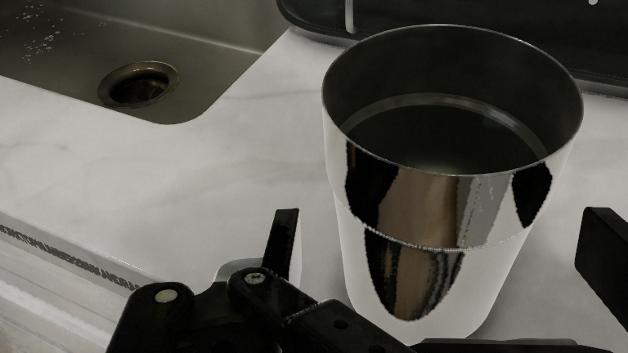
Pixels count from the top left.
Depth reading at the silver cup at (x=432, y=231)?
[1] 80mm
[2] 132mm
[2]
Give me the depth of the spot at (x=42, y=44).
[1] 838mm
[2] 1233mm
[1]
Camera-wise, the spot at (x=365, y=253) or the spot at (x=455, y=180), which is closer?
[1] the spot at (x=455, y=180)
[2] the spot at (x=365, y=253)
[1]
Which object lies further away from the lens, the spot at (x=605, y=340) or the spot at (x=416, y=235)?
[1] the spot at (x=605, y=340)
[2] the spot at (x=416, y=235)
[1]
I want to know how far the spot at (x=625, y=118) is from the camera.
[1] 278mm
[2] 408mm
[1]
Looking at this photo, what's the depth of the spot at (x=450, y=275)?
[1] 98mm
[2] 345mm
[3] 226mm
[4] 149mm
[4]
